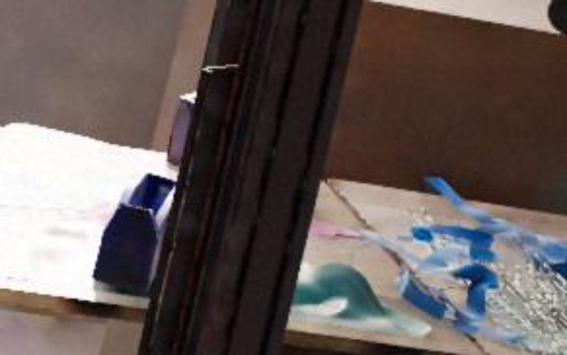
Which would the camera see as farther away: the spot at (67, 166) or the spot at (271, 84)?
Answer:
Measured from the camera, the farther of the spot at (67, 166) and the spot at (271, 84) is the spot at (67, 166).
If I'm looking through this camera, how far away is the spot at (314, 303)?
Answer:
The spot at (314, 303) has a depth from the camera of 3.69 m.
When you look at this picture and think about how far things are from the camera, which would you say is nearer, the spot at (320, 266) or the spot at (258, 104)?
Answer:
Comparing the spot at (320, 266) with the spot at (258, 104), the nearer to the camera is the spot at (258, 104).
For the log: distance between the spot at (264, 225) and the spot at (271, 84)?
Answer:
The Euclidean distance from the spot at (264, 225) to the spot at (271, 84) measures 0.15 m.
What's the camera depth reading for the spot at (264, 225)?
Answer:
From the viewpoint of this photo, the spot at (264, 225) is 3.08 m away.
